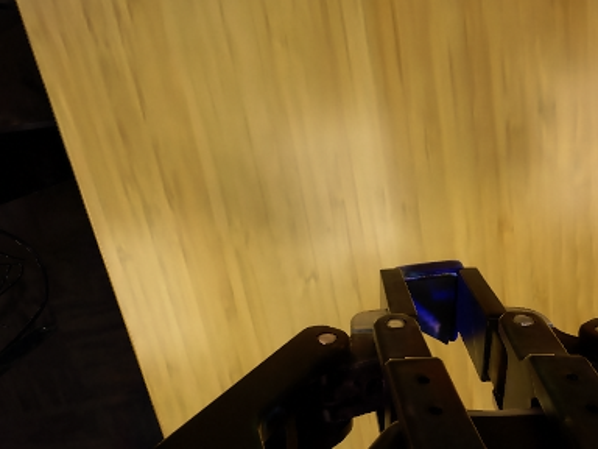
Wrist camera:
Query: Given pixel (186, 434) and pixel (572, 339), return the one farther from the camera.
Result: pixel (572, 339)
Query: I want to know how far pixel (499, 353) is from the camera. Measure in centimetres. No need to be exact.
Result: 12
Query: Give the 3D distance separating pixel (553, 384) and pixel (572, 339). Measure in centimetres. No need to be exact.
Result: 4
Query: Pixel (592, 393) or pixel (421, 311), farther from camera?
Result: pixel (421, 311)
